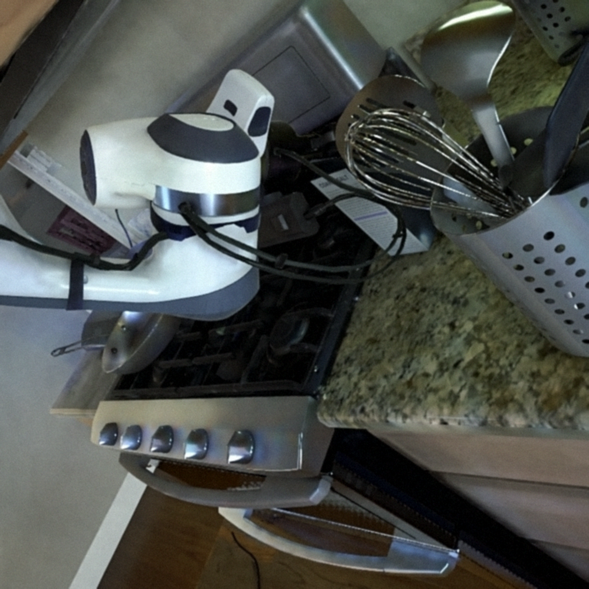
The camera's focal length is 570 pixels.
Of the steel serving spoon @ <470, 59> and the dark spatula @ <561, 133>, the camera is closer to the dark spatula.
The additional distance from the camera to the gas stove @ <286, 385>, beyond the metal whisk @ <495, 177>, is 0.317 m.
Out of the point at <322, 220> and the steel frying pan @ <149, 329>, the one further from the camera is the steel frying pan @ <149, 329>.
